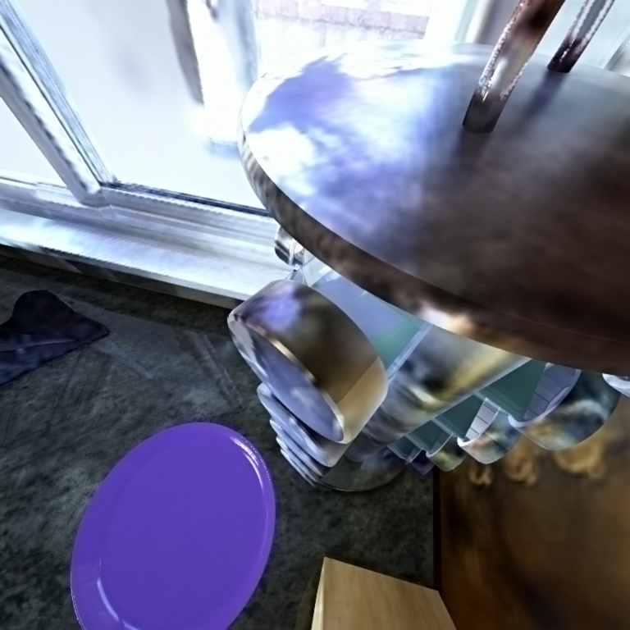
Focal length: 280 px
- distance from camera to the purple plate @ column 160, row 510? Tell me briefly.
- Its depth is about 28.9 centimetres.
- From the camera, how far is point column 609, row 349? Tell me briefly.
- Somewhere near 4.1 centimetres.
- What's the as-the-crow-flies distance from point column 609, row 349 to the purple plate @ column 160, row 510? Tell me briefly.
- It comes to 37.9 centimetres.
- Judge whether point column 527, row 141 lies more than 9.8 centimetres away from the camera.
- No.
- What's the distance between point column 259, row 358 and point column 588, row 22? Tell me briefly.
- It's about 13.6 centimetres.
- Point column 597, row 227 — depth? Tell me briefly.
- Maybe 5.0 centimetres.
